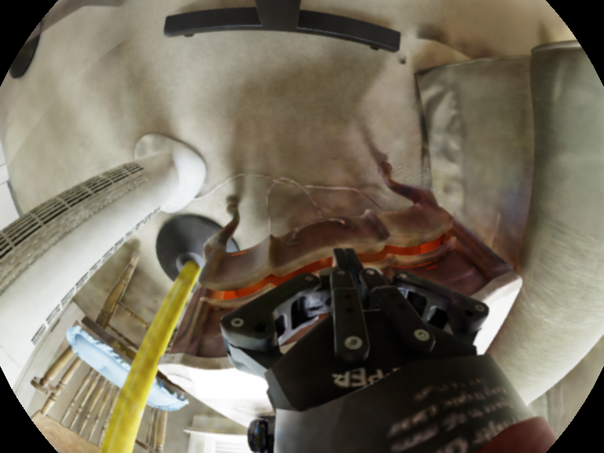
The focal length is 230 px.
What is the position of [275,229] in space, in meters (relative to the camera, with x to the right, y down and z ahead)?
(-0.089, 0.009, 0.769)

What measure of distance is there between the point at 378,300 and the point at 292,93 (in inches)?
24.80

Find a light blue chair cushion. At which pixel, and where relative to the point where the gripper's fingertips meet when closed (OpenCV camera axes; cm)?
(119, 369), offset (-60.1, 42.2, 28.7)

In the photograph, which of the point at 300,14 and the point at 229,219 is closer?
the point at 300,14

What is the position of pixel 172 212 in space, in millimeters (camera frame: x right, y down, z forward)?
(-442, -47, 697)

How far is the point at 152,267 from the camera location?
818mm

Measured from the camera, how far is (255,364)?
2.96 inches

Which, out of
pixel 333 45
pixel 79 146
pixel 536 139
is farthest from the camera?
pixel 79 146

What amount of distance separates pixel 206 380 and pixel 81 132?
3.105 feet

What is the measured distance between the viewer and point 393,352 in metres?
0.07

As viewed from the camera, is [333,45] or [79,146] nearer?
[333,45]

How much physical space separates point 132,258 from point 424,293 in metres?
0.94

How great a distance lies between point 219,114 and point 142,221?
1.207 ft

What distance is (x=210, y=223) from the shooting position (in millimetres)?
722

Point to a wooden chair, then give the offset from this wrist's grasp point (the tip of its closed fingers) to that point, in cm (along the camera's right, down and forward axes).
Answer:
(74, 351), offset (-81.0, 40.1, 24.7)

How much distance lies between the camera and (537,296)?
18.6cm

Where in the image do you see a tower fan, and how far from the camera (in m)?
(61, 232), 0.197 m

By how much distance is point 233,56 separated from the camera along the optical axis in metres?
0.50

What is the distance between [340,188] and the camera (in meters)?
0.71

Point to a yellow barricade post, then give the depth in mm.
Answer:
(176, 241), 713 mm

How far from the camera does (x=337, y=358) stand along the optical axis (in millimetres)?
66
